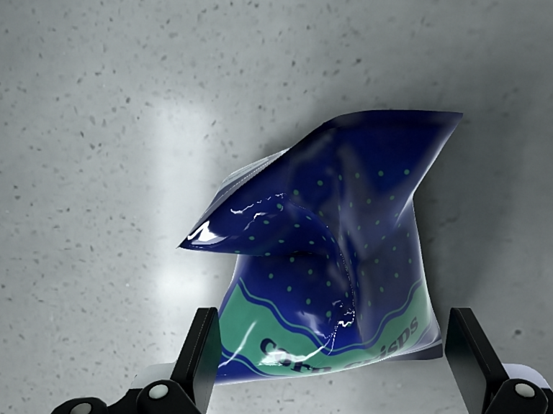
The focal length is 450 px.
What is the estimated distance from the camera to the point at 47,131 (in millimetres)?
246

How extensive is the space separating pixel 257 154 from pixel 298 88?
0.134ft

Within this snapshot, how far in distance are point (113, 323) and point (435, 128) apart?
8.01 inches

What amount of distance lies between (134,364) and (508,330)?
216mm

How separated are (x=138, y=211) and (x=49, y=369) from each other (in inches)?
4.32

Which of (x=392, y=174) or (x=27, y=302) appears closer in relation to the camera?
(x=392, y=174)

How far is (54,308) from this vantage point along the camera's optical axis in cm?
26.3

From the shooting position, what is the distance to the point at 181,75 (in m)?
0.235

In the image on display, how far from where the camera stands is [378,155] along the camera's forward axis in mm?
188

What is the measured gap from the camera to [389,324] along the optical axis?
197 mm

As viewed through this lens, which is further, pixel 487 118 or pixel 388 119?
pixel 487 118

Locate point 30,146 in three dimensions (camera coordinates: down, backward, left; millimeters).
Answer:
(-32, -248, 130)

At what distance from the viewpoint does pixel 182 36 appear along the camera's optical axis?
23.2 cm

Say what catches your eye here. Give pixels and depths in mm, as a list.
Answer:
- blue chip bag [330,215]: 174 mm

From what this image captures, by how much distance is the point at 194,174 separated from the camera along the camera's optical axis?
24.4 centimetres

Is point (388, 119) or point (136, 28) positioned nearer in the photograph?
point (388, 119)

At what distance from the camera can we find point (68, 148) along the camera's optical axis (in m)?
0.247

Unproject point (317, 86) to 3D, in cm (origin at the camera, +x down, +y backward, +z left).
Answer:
(-6.2, -23.0, -2.1)
